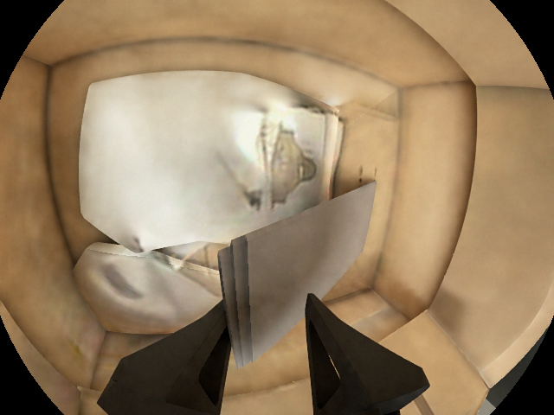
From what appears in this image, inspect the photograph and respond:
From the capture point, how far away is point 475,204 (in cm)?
12.0

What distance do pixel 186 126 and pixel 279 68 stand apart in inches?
3.63

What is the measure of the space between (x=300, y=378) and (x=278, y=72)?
0.279 m

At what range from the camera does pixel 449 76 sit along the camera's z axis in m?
0.116

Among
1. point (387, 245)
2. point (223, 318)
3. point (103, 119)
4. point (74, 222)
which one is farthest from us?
point (387, 245)

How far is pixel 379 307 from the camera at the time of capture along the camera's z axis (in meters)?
0.242

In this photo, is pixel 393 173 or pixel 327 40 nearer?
pixel 327 40

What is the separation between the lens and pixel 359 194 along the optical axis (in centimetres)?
16.9

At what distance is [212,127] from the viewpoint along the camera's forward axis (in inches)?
5.11

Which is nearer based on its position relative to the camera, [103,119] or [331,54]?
[103,119]

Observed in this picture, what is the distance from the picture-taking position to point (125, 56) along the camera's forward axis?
0.328 ft

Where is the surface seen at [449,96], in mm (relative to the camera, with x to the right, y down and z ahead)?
(175, -113, 133)

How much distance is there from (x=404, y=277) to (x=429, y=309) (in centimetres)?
6.0

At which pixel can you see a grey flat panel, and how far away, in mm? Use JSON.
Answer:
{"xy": [245, 353], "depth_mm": 95}

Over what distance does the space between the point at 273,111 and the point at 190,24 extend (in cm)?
9.5

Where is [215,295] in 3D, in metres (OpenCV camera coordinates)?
(-0.060, 0.086, 0.183)

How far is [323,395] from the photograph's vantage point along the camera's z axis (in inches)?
2.47

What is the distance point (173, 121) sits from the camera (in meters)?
0.121
